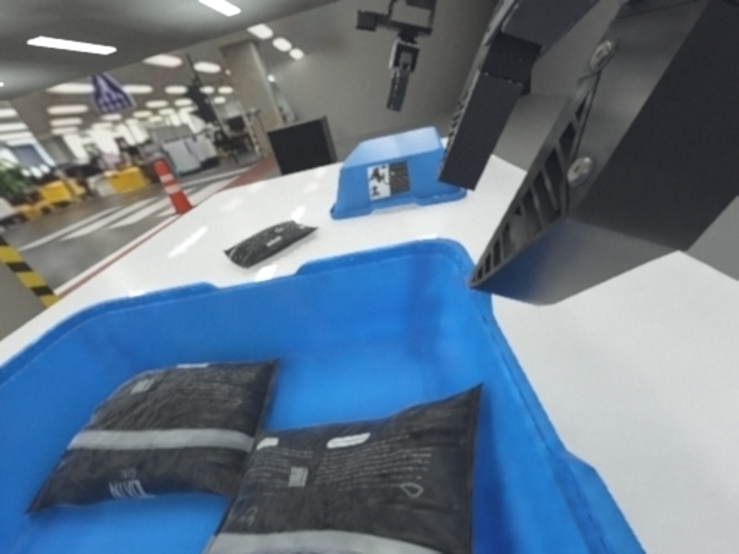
Between pixel (3, 394) and the black packet at (246, 254), what's closest to the camera?
=> Pixel (3, 394)
How do pixel (332, 403) and pixel (374, 492) compare, which is closer to the camera?
=> Pixel (374, 492)
How far into the scene is pixel (160, 377), counting from the camera?
=> 20.8 cm
Pixel (163, 535) — depth?
=> 16.1 cm
Figure out whether pixel (272, 279) or pixel (599, 525) is nearer the camera.
=> Pixel (599, 525)
